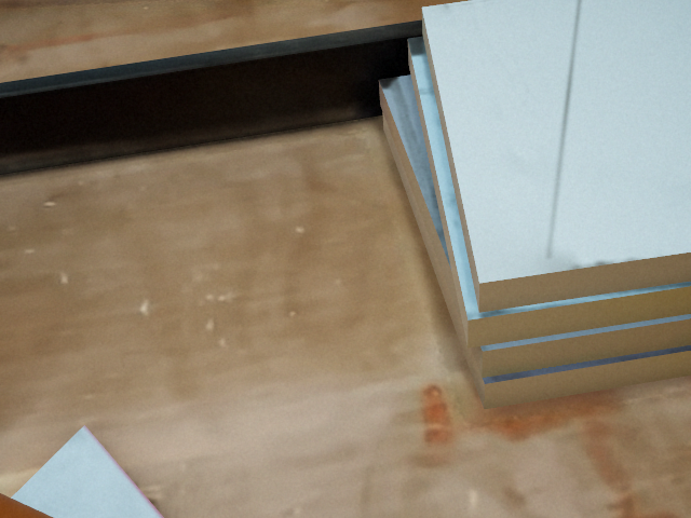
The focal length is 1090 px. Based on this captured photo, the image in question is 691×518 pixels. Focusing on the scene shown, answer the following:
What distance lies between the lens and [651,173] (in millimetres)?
463

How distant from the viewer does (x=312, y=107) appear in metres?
0.61

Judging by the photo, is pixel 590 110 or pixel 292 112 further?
pixel 292 112

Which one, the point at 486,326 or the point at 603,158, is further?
the point at 603,158

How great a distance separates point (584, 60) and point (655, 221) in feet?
0.39

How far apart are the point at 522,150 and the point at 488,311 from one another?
86 mm

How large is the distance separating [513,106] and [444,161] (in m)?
0.04

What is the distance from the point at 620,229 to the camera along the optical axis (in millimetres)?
438

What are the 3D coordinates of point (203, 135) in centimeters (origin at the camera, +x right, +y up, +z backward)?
(-7.9, 6.9, -60.8)

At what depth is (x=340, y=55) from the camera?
58.8 cm

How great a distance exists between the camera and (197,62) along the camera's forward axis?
1.913 feet

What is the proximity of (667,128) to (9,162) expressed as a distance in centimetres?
34.7

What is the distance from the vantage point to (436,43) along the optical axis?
549 millimetres

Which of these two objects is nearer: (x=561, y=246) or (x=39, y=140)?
(x=561, y=246)

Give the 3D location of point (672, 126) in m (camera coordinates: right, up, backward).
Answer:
(0.145, 0.059, -0.485)

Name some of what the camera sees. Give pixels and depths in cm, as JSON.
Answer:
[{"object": "black metal fence", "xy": [80, 132], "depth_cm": 59.3}, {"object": "tile", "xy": [564, 322], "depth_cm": 43.9}]

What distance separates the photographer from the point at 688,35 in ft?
1.77

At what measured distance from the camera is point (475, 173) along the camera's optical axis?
18.55 inches
